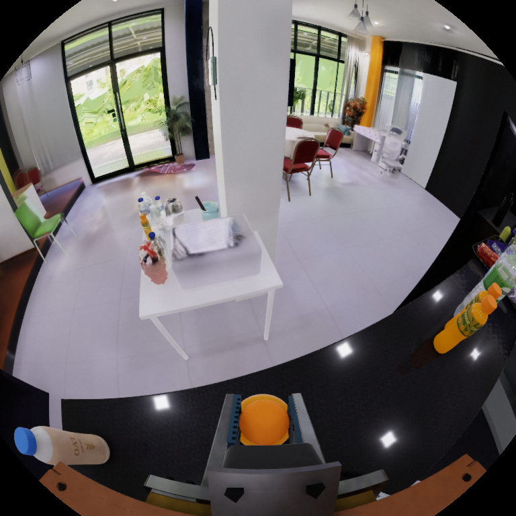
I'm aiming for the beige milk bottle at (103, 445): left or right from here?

left

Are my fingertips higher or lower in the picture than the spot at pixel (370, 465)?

higher

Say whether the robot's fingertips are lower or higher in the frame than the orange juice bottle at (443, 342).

lower

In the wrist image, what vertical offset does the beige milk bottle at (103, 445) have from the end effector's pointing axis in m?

down by 0.188

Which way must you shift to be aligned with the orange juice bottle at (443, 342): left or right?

right

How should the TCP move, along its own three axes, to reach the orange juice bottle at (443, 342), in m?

right by 0.353, down by 0.073, forward by 0.167

